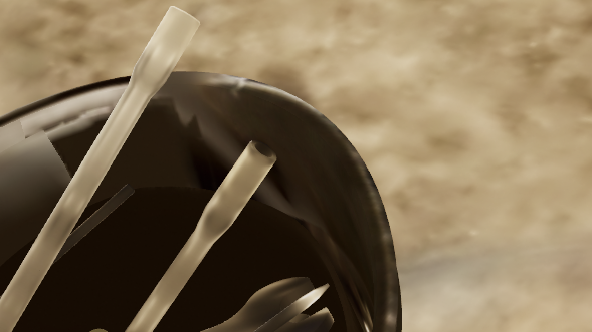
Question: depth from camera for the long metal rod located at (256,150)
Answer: Looks like 2.00 m.

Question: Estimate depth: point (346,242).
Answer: That's 1.99 m.

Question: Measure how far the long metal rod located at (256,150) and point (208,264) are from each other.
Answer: 0.11 m

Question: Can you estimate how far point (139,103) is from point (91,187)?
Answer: 0.05 m

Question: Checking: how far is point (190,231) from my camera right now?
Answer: Roughly 2.08 m.

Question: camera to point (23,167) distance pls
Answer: 2.07 m, roughly.

